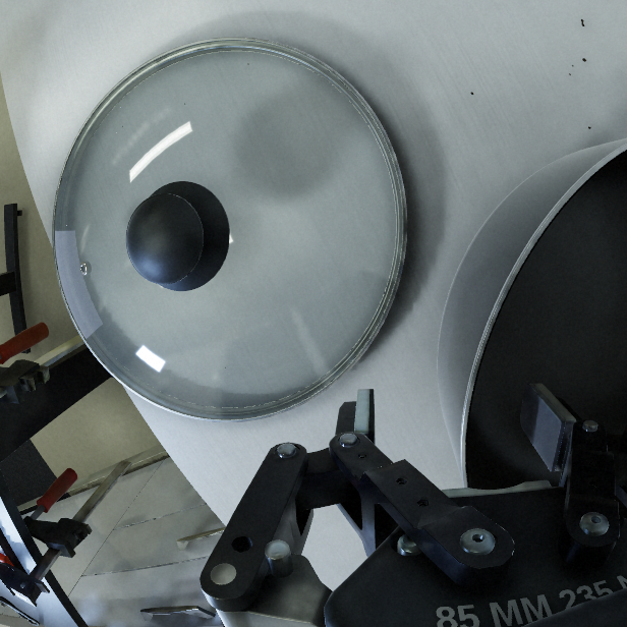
Measure the straight-line distance from pixel [425, 417] to the glass lid located at [215, 308]. (Unit: centimetres)
Answer: 15.1 cm
Calculate the distance from pixel [262, 531] to pixel [434, 607]. (Unit: centimetres)
Answer: 4.1 cm
If I'm looking through this camera, how far away is the glass lid located at [215, 308], in centimetres?
Answer: 21.6 cm
Need to know the nearer one: pixel [425, 417] or pixel [262, 531].
Answer: Pixel [262, 531]
Give the depth of pixel [109, 422] relative to the camera. (Unit: centimetres)
Answer: 145.5 cm
Depth check: which is nearer the camera, pixel [434, 607] or pixel [389, 507]?
Answer: Pixel [434, 607]
How long would a straight line from pixel [497, 481] to pixel [389, 507] be, in centimetres?
Answer: 18.0 cm
